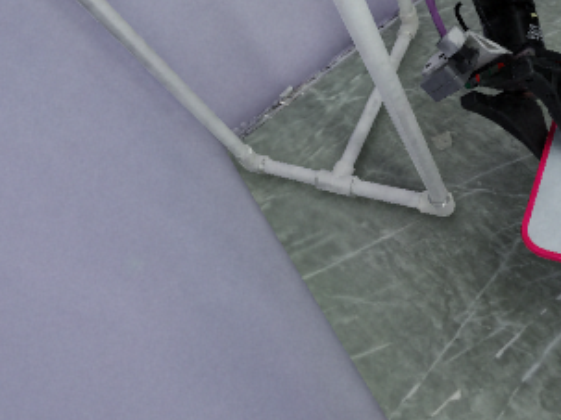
Q: the surface at [8, 45] further from lens than the surface at [413, 187]
A: No
Q: The surface at [197, 272] — depth? In meters, please.
A: 0.437
Q: Quick one: depth of the surface at [548, 176]? In meters, please.
A: 0.423
Q: How far is the surface at [413, 187] from the surface at [145, 259]? In meters, please.
A: 0.506
Q: Please tell me the depth of the surface at [274, 417] as seen from the camera. In meters, please.
A: 0.382
